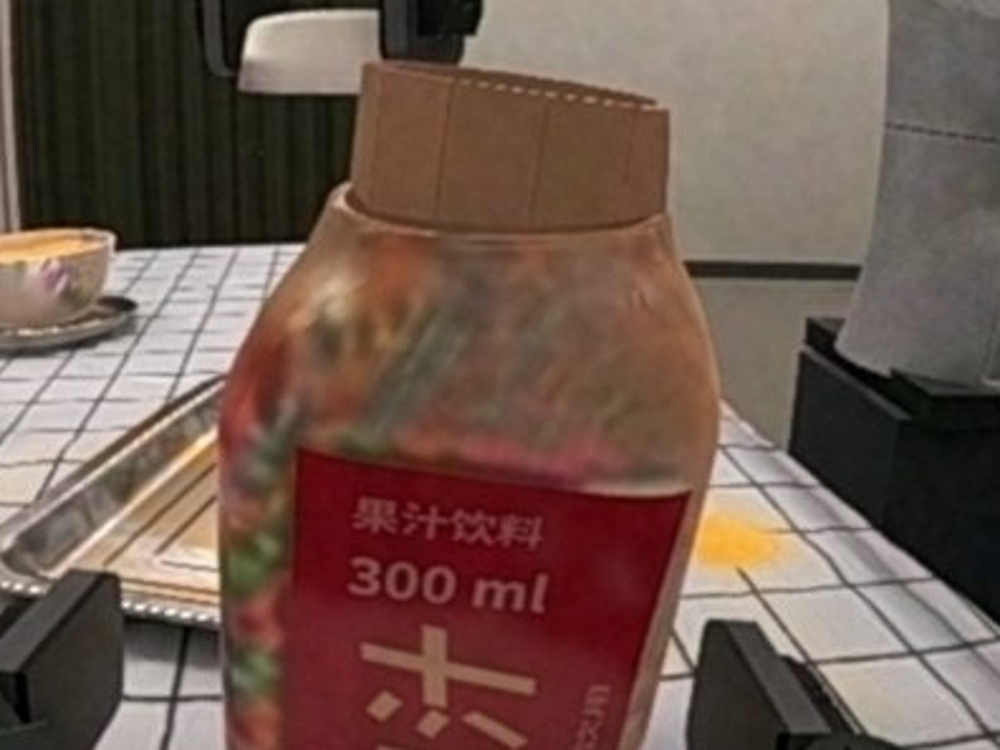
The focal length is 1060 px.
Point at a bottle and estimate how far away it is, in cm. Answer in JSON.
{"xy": [508, 352], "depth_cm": 10.6}
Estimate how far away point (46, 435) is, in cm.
49.4
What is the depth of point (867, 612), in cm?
34.0
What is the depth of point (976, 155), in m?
0.51
